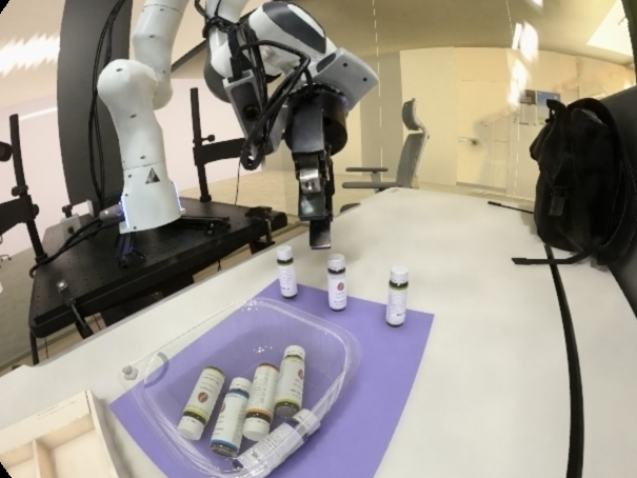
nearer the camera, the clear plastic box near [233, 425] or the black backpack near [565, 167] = clear plastic box
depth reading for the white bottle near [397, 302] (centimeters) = 30.3
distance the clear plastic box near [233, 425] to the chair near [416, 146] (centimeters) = 178.4
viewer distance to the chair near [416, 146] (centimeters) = 162.0
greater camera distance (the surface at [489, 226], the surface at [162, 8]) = surface at [489, 226]
